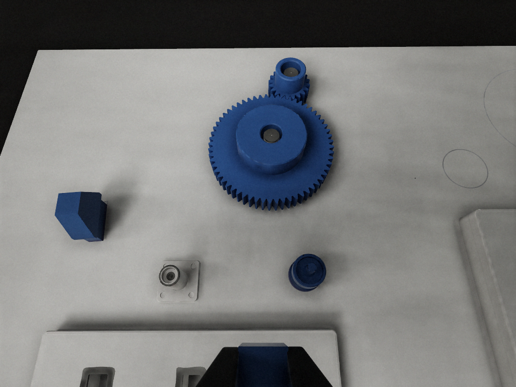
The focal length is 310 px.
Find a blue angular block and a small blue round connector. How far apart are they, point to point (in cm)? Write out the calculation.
Blue angular block: pixel (77, 210), depth ≈ 12.6 cm
Small blue round connector: pixel (311, 270), depth ≈ 12.0 cm
Difference in the image plane ≈ 9.5 cm
Depth difference = 12.6 - 12.0 = 0.6 cm
Distance = √(difference in the image plane² + depth difference²) = √(9.5² + 0.6²) = 9.5 cm
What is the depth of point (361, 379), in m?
0.12
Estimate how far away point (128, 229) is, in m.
0.15
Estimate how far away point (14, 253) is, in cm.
14.5
